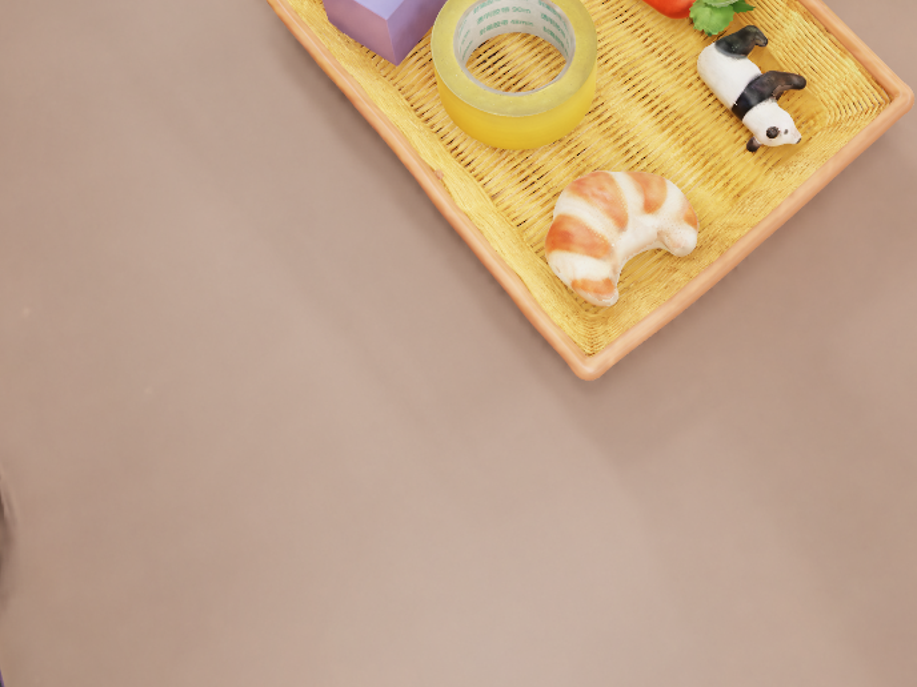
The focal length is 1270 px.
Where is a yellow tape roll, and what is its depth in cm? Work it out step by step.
Location: (496, 128)
Edges: (433, 61), (596, 61)
Apparent size = 596 − 433 = 163 px
Physical size ≈ 10.7 cm
Depth = focal length × physical size / apparent size = 1270 × 10.7 / 163 = 83.4 cm
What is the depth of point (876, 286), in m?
0.843
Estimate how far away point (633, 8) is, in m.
0.907
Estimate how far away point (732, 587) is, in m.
0.766
